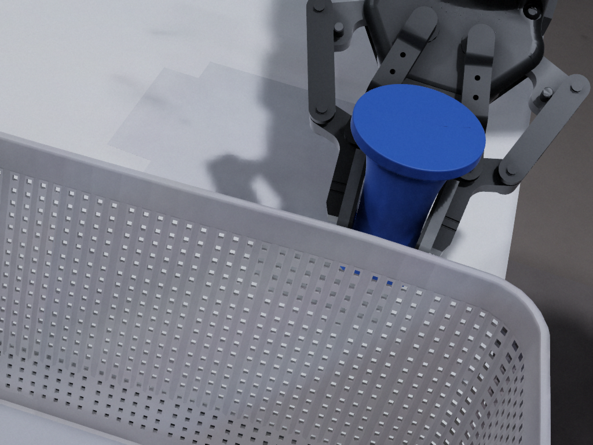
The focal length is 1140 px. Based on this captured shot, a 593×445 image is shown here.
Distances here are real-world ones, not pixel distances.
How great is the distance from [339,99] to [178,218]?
33.1 centimetres

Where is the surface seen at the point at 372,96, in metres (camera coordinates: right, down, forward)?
(0.032, -0.054, 0.484)

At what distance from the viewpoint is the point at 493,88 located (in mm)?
505

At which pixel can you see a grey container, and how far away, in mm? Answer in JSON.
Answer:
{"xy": [169, 199], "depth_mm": 388}

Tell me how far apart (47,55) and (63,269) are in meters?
0.297

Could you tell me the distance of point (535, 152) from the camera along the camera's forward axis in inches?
19.55

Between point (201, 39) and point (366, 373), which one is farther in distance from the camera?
point (201, 39)

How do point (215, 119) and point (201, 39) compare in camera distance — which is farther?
point (201, 39)

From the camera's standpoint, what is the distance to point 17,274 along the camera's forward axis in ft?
1.378

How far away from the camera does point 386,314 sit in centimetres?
39.2

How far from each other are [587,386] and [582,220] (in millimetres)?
447

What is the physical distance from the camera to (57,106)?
0.638m

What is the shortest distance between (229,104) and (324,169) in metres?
0.078

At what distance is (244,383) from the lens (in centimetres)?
42.3

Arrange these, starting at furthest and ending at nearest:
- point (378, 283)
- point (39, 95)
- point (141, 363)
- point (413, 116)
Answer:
point (39, 95), point (413, 116), point (141, 363), point (378, 283)

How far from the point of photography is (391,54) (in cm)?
50.2

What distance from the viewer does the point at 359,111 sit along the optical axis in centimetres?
47.5

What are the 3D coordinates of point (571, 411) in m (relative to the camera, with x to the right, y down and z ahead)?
(0.400, 0.275, 1.654)
